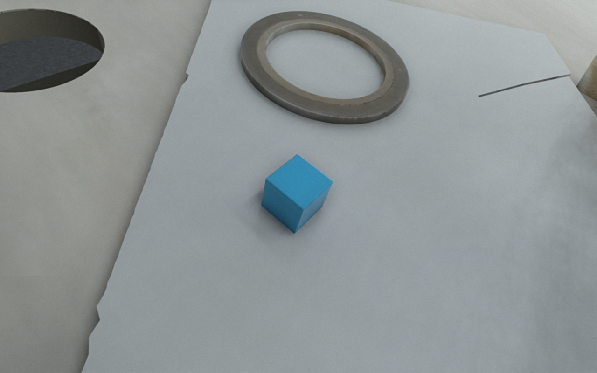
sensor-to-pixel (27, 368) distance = 11.4 cm
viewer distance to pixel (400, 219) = 16.4 cm
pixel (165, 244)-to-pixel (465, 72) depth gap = 11.5 cm
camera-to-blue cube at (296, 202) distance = 13.4 cm
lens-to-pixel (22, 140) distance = 16.3 cm
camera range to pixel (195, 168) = 16.0 cm
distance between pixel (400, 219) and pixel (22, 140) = 17.9 cm
